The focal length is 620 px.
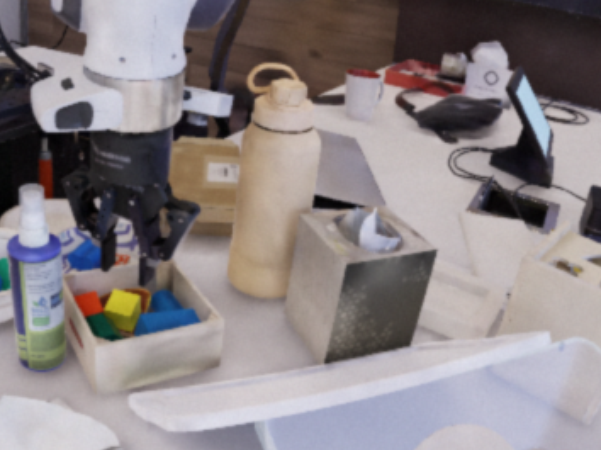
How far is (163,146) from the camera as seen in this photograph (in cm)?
51.5

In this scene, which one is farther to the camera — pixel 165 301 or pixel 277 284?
pixel 277 284

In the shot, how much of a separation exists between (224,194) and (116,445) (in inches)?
18.97

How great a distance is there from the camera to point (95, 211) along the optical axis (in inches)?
23.34

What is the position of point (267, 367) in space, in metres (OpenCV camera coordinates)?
(-0.031, 0.148, 0.633)

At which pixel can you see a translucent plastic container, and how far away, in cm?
(314, 394), 40.8 cm

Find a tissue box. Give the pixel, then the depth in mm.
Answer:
(359,292), 608 mm

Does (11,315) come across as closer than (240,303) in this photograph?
Yes

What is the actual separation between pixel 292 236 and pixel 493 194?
589 millimetres

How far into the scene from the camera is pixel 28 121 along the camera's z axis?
78.3cm

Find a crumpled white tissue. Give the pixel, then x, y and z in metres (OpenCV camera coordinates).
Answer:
(60, 437), at (-0.187, 0.180, 0.462)

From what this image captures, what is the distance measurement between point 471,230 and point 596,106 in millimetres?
1206

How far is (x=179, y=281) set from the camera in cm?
66.5

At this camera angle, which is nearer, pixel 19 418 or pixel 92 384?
pixel 19 418

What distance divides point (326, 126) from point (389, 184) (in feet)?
1.059

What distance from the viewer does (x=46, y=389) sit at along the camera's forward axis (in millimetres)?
544

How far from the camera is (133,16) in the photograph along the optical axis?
42.6 cm

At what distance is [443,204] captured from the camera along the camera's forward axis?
1.067 m

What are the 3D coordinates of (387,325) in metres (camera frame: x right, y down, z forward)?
(0.094, 0.106, 0.650)

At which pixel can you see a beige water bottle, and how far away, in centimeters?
[265, 158], 66.3 centimeters

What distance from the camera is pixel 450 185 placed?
45.23 inches
